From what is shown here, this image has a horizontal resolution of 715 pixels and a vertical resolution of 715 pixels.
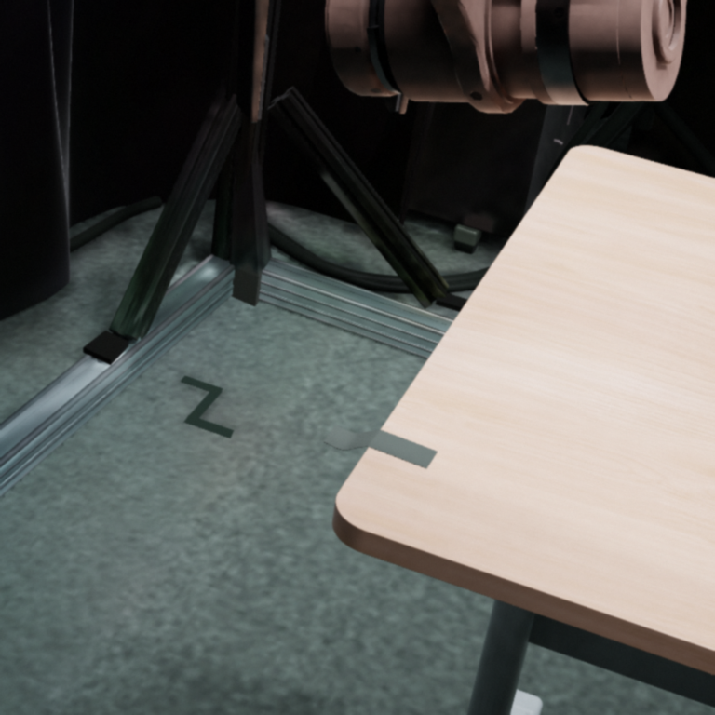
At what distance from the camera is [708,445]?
3.175 feet

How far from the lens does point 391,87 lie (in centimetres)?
66.3

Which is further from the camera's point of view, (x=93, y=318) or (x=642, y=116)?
(x=642, y=116)

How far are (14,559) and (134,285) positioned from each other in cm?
47.5

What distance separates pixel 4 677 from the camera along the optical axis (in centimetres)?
161.3

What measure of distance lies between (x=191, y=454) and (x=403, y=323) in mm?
416

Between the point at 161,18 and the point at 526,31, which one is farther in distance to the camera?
the point at 161,18

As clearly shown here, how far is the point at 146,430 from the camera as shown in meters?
2.013

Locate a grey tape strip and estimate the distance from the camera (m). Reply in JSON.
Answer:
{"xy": [400, 448], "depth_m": 0.919}

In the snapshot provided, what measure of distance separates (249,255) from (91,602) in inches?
28.03

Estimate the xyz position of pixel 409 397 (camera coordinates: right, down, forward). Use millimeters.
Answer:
(32, 25, 967)

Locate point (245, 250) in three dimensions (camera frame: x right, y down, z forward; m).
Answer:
(-0.165, -0.157, 2.284)

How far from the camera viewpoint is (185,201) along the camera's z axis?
213.5cm

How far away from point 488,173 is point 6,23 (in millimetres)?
809

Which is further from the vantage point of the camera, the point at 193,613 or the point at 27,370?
the point at 27,370

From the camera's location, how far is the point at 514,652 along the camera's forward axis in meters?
1.352

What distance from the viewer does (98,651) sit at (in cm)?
166.3

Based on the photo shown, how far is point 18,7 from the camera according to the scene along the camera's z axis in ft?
6.612
